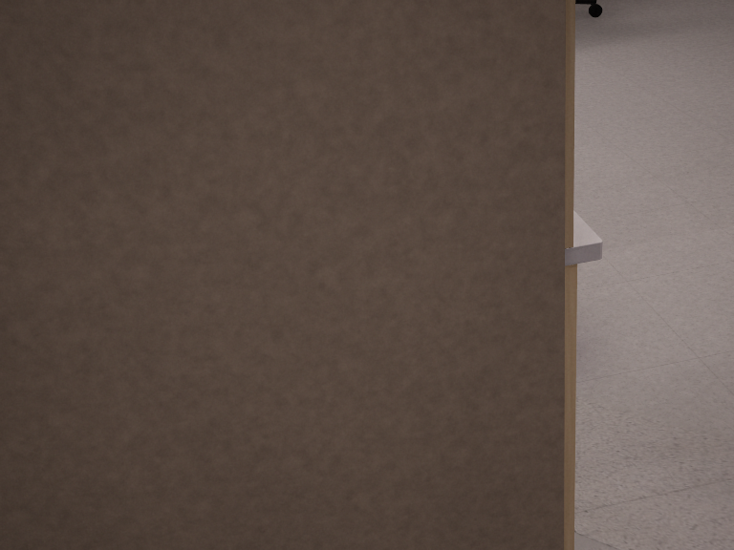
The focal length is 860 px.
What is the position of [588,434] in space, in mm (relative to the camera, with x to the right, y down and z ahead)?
(367, 266, 1434)

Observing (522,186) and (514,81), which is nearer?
(514,81)

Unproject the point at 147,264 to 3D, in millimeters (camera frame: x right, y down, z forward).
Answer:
(-185, -8, 727)

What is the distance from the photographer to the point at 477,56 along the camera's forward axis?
2.269ft

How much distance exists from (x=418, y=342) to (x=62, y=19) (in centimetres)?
41.0

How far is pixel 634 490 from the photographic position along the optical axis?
4.310 feet

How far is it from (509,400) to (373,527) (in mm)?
202

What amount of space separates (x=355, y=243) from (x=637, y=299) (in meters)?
1.18

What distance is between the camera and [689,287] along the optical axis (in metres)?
1.79

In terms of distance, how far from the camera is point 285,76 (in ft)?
2.21

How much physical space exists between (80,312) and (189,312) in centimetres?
9.1

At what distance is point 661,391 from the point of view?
59.46 inches

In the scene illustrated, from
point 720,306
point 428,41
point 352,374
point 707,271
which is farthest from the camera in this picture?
point 707,271

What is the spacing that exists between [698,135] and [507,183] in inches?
77.85

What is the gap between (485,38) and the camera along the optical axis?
27.00 inches

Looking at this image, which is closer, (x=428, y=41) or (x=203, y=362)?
(x=428, y=41)

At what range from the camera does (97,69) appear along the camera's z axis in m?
0.65

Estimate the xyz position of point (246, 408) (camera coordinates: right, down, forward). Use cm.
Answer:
(-11.4, 12.5, 81.2)

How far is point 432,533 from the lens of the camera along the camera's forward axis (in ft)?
3.05

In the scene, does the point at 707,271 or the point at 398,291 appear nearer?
the point at 398,291

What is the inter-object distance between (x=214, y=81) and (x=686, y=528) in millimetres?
960

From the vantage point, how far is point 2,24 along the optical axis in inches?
24.41

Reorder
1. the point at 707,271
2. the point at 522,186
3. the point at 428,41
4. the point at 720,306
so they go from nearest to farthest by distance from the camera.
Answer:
the point at 428,41 < the point at 522,186 < the point at 720,306 < the point at 707,271
